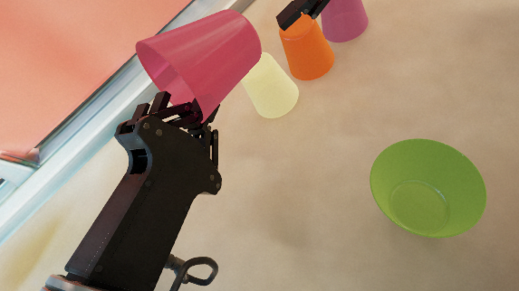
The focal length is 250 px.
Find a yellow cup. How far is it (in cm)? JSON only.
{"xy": [260, 87], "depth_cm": 33.6}
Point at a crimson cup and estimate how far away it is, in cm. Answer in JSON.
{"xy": [225, 49], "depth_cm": 18.7}
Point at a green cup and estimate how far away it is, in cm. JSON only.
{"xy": [418, 183], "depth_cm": 26.2}
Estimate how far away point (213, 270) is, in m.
0.147
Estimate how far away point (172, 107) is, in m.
0.181
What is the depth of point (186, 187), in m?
0.176
